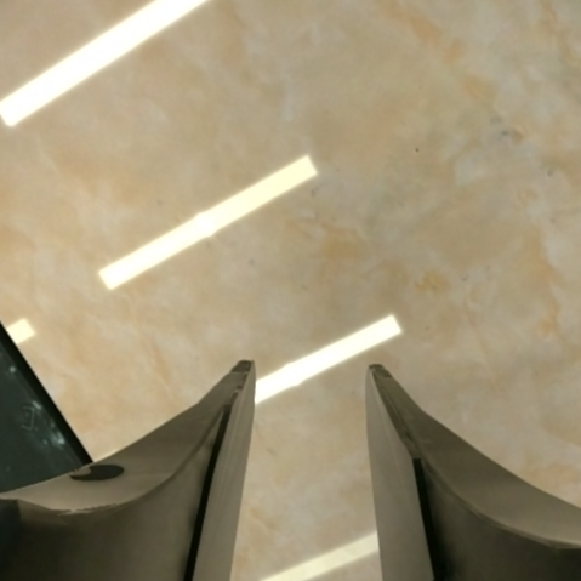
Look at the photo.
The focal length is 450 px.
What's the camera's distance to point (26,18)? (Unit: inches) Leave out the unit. 8.1
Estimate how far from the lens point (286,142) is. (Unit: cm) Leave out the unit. 21.2
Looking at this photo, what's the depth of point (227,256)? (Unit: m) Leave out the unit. 0.223
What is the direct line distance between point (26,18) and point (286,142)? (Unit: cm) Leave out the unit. 13.0
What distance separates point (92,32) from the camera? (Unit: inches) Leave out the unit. 8.1
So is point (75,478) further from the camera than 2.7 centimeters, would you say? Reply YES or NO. YES
